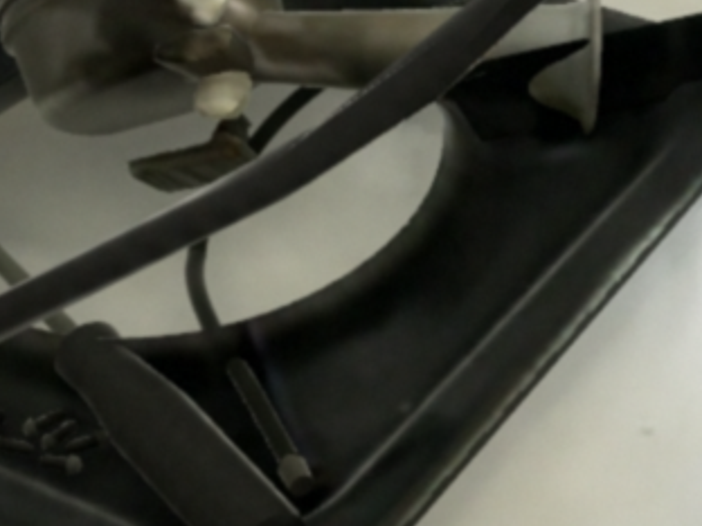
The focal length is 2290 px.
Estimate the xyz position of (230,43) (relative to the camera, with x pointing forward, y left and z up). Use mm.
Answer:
(538, 28, 51)

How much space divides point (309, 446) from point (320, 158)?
0.22 m

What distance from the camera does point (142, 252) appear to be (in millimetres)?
293

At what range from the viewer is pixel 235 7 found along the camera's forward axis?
0.55 metres

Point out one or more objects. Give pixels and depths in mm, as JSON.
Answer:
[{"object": "black handled screwdriver", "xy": [190, 464], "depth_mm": 463}]

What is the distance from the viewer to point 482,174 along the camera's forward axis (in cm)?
54.5

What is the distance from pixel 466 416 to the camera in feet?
1.56

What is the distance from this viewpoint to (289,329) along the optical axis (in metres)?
0.50

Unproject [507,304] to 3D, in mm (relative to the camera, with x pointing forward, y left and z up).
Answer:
(514, -35, -9)

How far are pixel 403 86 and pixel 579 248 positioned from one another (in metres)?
0.25

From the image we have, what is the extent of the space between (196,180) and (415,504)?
12.3 centimetres

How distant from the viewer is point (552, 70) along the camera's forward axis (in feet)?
1.78

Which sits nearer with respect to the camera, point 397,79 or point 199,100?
point 397,79

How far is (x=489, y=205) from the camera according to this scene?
0.54 metres

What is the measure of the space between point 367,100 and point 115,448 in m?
0.24

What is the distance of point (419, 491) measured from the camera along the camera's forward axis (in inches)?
18.15

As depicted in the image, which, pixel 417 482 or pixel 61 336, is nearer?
pixel 417 482

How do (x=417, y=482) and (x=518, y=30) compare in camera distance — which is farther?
(x=518, y=30)
